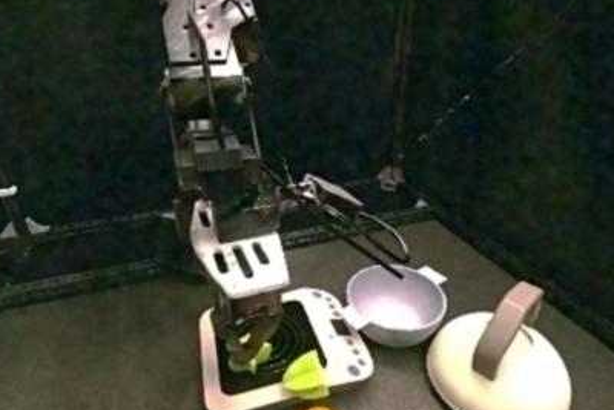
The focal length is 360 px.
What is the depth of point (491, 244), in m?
0.607
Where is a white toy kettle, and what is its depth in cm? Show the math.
Position in the image: (518, 378)
Opposite edges: (436, 387), (557, 352)
Span in the image = sqrt((557 - 436)**2 + (387 - 352)**2) = 126 px
Actual span ~ 12.2 cm
Depth = focal length * actual span / span in the image = 360 * 12.2 / 126 = 34.9 cm
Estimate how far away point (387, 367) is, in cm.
41.7
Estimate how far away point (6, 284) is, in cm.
55.6
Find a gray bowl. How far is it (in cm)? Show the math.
Position in the image: (382, 317)
Opposite edges: (346, 306), (446, 306)
Span in the image = 446 - 346 = 100 px
Actual span ~ 12.2 cm
Depth = focal length * actual span / span in the image = 360 * 12.2 / 100 = 43.9 cm
